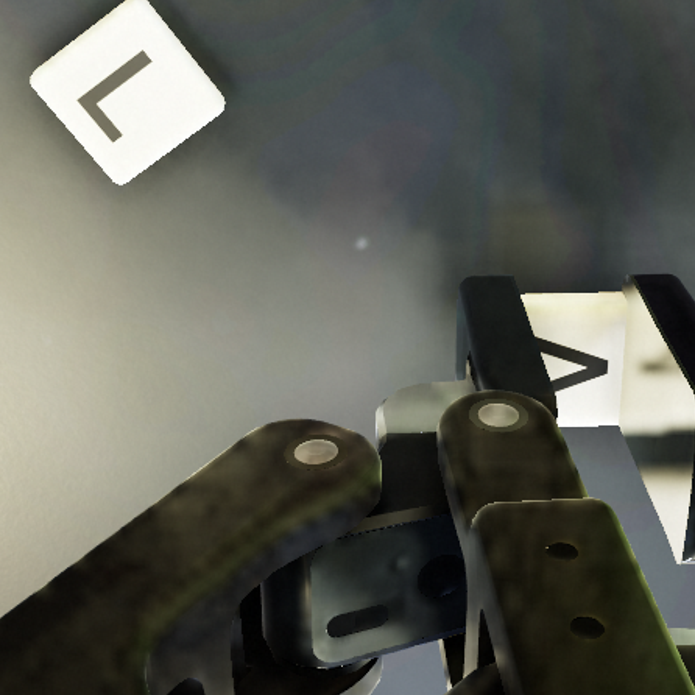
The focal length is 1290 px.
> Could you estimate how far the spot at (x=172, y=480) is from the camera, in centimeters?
About 19.9 cm.
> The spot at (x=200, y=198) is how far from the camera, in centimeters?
17.9 cm.
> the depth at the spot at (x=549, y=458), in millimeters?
Close to 119 mm.
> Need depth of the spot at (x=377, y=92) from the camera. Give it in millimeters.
The spot at (x=377, y=92) sits about 173 mm away.
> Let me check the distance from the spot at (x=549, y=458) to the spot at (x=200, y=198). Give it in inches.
Best guess: 3.1 in.
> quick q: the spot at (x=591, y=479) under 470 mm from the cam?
Yep
